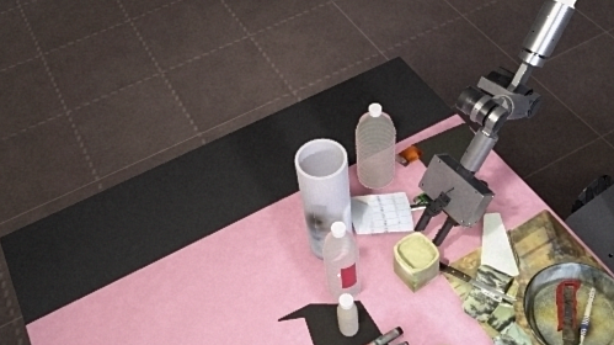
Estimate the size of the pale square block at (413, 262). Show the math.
Actual size ≈ 10.4 cm
Opposite edges: (398, 275), (434, 245)
Size in pixels = √((434 − 398)² + (275 − 245)²) = 47 px
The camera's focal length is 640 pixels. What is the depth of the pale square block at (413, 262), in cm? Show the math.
Depth = focal length × actual size / size in pixels = 640 × 10.4 / 47 = 141.6 cm
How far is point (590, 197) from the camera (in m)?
2.16
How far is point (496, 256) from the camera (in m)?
1.41
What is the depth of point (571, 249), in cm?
140.8
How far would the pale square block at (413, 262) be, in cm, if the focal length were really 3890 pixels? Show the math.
Depth = focal length × actual size / size in pixels = 3890 × 10.4 / 47 = 860.8 cm
